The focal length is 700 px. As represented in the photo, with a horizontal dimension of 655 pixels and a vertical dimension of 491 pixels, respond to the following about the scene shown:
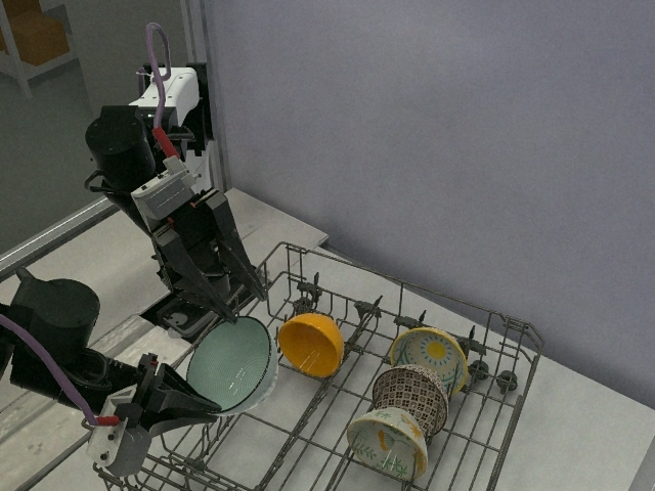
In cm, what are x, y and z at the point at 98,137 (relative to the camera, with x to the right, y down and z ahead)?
(-22.7, -10.7, 69.8)

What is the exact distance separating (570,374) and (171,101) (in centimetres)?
78.8

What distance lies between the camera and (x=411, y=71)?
1117mm

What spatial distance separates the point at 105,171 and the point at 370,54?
22.85 inches

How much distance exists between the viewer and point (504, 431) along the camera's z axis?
3.621 feet

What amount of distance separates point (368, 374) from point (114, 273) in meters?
0.548

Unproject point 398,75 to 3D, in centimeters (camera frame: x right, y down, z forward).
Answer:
(11.5, -27.5, 113.8)

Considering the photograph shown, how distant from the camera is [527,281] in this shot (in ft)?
3.899

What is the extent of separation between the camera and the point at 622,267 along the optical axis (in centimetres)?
105.7

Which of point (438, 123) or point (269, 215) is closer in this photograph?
point (438, 123)

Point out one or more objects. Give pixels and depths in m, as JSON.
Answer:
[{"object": "orange yellow bowl", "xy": [311, 352], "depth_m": 1.164}, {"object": "grey metal dish rack", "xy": [506, 381], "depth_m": 1.130}, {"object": "light teal bowl", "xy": [227, 354], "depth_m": 0.814}]

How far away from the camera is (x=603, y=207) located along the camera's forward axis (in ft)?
3.364

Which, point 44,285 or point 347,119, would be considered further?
point 347,119

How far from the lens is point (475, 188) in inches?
45.55

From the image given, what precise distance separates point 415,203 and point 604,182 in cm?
35.0

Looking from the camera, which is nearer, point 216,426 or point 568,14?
point 568,14

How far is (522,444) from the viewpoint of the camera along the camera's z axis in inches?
42.73

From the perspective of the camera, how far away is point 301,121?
1339 millimetres
